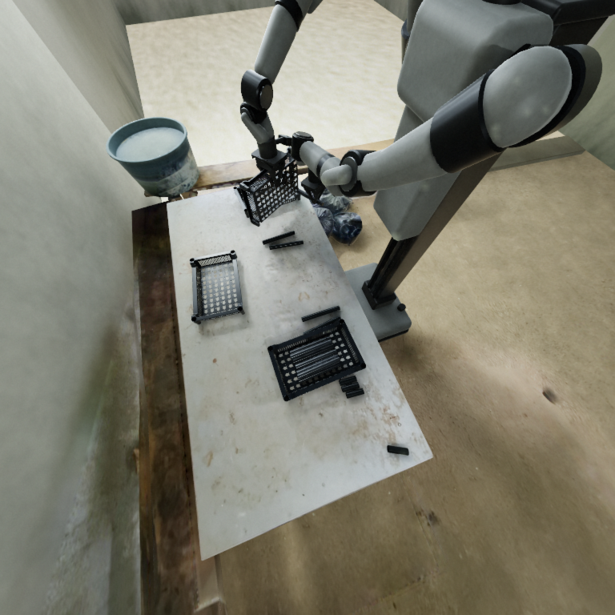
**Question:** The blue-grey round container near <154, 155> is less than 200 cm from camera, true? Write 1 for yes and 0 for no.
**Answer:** 1

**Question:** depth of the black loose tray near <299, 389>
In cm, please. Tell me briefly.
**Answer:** The z-distance from the camera to the black loose tray near <299, 389> is 62.3 cm.

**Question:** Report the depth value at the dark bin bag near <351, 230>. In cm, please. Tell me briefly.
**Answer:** The estimated depth of the dark bin bag near <351, 230> from the camera is 157.0 cm.

